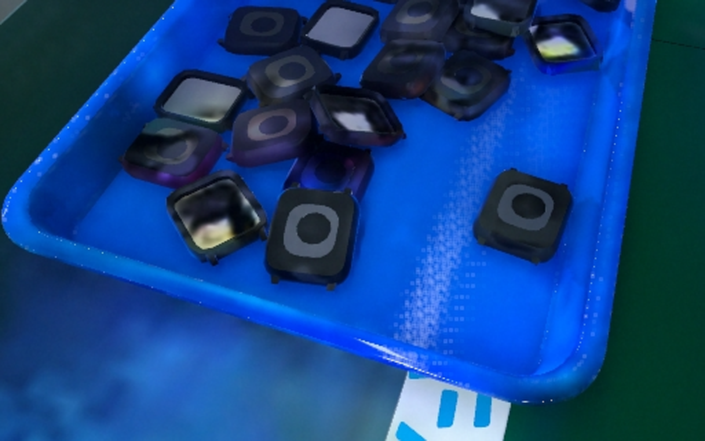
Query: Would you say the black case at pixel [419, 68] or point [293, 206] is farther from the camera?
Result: Between the black case at pixel [419, 68] and point [293, 206], the more distant from the lens is the black case at pixel [419, 68].
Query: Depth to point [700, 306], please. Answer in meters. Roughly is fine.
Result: The range from the camera to point [700, 306] is 0.28 metres.
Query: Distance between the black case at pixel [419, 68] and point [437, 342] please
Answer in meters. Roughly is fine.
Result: The real-world distance between the black case at pixel [419, 68] and point [437, 342] is approximately 0.15 metres.
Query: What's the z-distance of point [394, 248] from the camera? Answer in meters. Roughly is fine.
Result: The depth of point [394, 248] is 0.29 metres.
